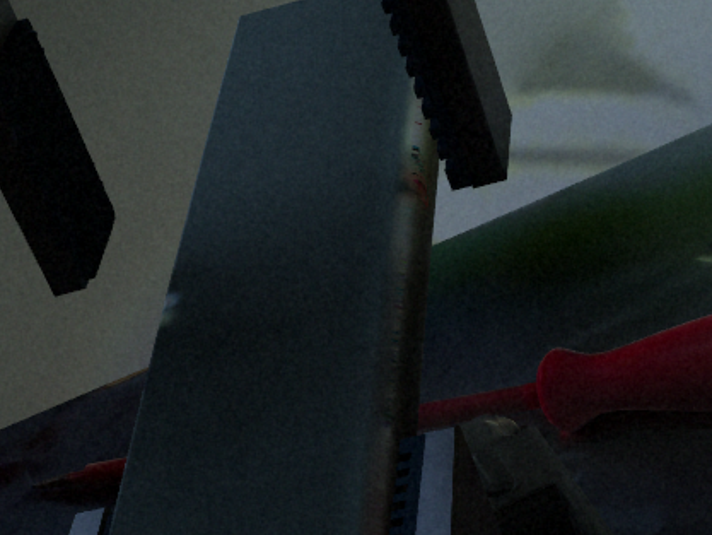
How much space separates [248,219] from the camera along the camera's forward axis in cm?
48.0

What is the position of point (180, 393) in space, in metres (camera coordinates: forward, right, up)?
(0.438, -0.028, -0.020)

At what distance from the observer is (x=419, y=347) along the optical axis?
439mm

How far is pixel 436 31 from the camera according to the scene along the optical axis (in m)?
0.434

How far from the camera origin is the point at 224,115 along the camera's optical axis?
519 mm

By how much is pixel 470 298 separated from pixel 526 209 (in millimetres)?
46

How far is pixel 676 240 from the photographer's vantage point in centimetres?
78.1

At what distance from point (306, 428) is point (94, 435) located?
391mm

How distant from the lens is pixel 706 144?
82.2 centimetres

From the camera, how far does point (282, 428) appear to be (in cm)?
42.0

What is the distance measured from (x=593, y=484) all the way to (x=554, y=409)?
0.023m

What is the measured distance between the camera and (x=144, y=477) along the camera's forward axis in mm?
421

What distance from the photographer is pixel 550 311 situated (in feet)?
2.533

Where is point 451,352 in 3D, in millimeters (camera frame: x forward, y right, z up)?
(772, 27, -24)

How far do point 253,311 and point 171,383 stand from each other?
2.0 centimetres

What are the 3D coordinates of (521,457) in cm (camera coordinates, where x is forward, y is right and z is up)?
(63.7, 3.9, -4.4)
